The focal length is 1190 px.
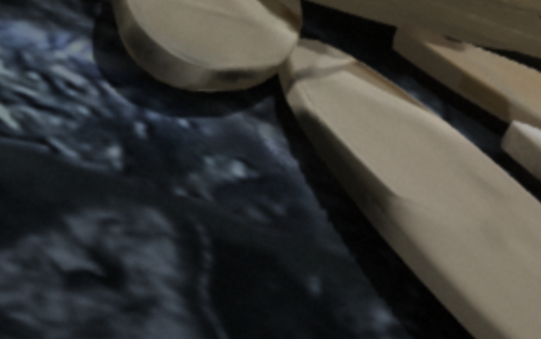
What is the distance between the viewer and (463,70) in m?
0.165

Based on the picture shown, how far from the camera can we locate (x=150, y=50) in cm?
12.4

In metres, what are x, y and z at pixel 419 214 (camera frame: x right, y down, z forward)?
(0.015, 0.004, 0.116)

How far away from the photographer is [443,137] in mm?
138

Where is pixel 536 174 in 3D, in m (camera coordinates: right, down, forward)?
(0.034, 0.001, 0.151)

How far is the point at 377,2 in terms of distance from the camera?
0.581 ft

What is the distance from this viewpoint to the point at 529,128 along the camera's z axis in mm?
155

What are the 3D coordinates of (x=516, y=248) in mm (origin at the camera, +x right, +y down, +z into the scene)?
(24, 8, 119)

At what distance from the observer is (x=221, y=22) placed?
0.135m

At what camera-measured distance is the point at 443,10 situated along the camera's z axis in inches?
7.01

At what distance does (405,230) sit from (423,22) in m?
0.076

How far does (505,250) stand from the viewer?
0.385 feet

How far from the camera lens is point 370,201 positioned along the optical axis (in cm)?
11.6
